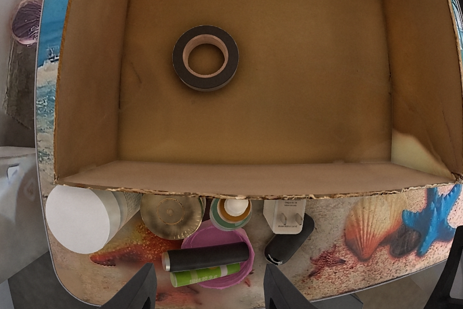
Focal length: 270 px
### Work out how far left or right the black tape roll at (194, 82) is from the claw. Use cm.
1.5 to the left

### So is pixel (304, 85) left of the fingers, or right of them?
right

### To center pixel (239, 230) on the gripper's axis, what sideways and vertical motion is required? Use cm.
2.5 to the right, 7.3 down

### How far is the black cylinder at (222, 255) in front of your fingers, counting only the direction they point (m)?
0.095

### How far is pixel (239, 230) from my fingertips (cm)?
13.8

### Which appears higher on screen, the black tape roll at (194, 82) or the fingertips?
the black tape roll at (194, 82)

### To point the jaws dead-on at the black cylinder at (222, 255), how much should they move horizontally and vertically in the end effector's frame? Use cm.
1.0 to the right, 8.7 down

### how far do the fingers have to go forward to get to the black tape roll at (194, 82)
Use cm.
15.4

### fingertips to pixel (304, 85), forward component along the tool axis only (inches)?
6.7

